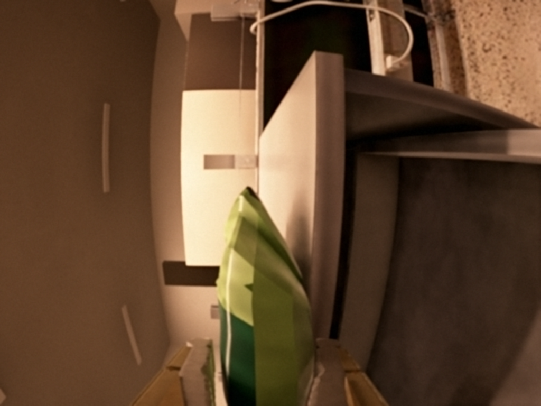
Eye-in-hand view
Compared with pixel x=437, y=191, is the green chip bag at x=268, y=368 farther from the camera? nope
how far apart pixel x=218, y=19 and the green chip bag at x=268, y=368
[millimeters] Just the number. 930
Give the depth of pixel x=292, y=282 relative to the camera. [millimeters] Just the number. 145
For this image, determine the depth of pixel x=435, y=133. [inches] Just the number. 11
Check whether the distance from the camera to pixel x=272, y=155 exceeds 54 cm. nope
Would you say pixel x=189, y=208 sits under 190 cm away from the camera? yep
